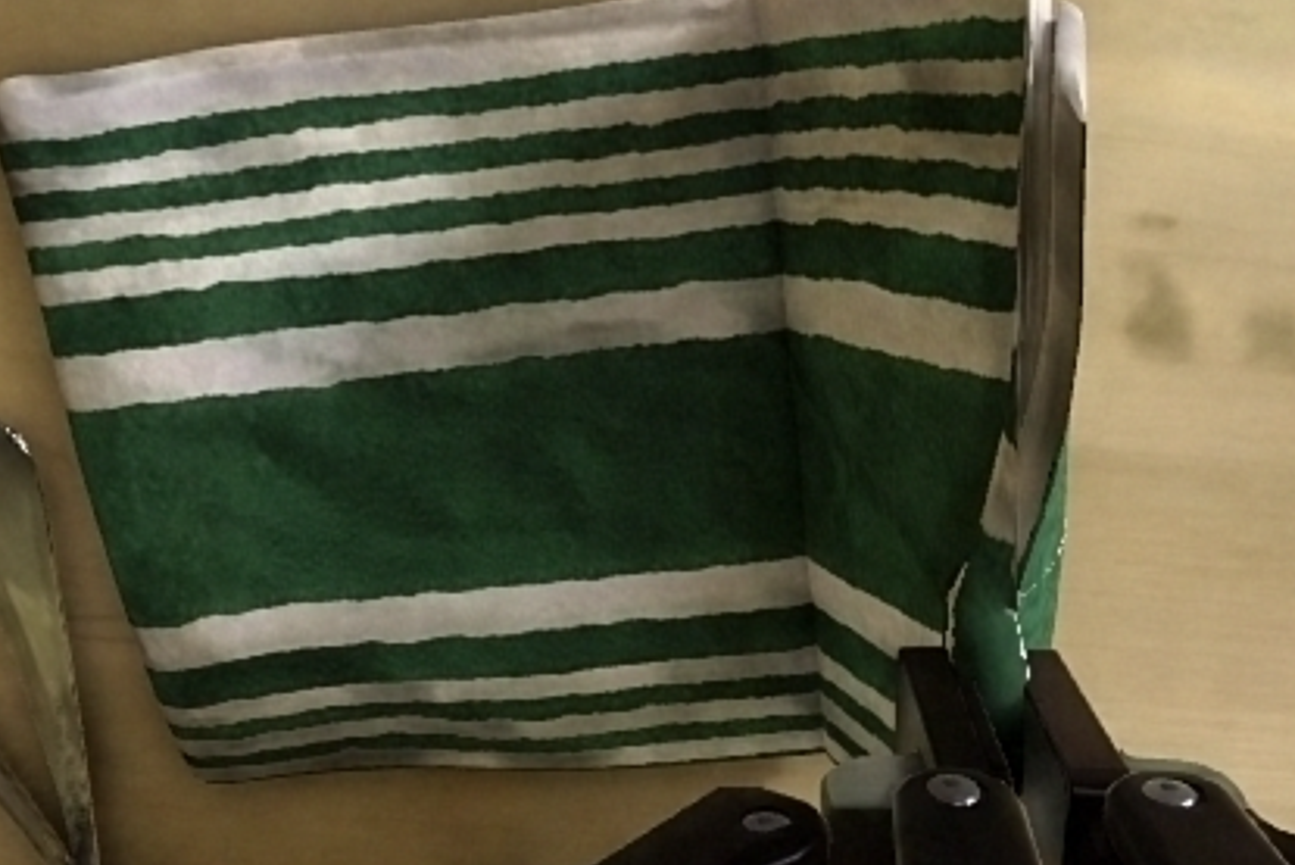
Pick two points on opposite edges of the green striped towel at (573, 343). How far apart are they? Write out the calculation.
True size: about 17.7 cm
Opposite edges: (525, 12), (635, 767)
Apparent size = sqrt((635 - 525)^2 + (767 - 12)^2) = 763 px
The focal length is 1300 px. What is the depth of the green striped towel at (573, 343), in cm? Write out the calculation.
Distance = focal length * true size / apparent size = 1300 * 17.7 / 763 = 30.2 cm
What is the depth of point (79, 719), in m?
0.32
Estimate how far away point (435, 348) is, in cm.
29.1
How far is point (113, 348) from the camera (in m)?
0.29
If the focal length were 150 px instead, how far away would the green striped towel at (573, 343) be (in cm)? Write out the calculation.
Distance = focal length * true size / apparent size = 150 * 17.7 / 763 = 3.5 cm
